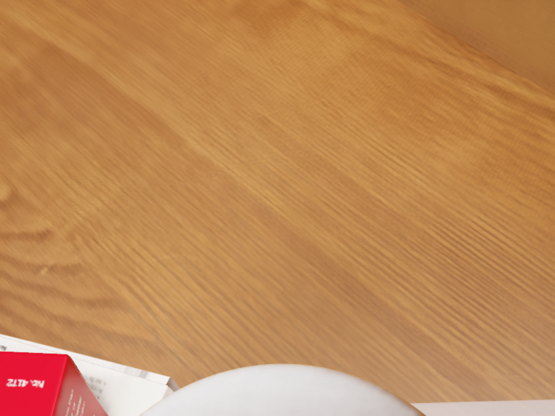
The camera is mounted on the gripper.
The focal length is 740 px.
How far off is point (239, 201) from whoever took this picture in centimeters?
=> 40.1
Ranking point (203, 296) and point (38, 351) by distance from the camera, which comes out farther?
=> point (203, 296)
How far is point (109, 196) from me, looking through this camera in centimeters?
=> 41.4
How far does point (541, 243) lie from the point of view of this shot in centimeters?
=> 36.5
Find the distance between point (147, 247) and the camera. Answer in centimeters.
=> 39.6
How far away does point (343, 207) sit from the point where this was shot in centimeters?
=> 39.0
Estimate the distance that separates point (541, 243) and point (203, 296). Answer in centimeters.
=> 17.3
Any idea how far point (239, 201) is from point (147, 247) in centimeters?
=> 5.5
